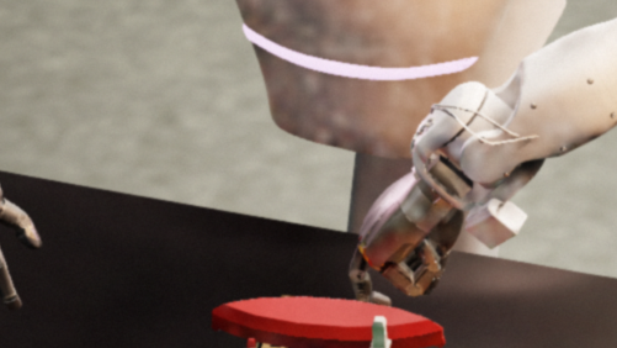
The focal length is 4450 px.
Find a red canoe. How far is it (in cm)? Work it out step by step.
Position in the image: (309, 321)
Edges: (211, 316), (443, 333)
Size in the image = √((443 − 211)² + (333 − 316)²) = 233 px
True size ≈ 23.0 cm
Depth = focal length × true size ÷ size in the image = 4450 × 23.0 ÷ 233 = 439.3 cm
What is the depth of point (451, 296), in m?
4.654
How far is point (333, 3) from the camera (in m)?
4.470
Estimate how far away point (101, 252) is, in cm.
474.2
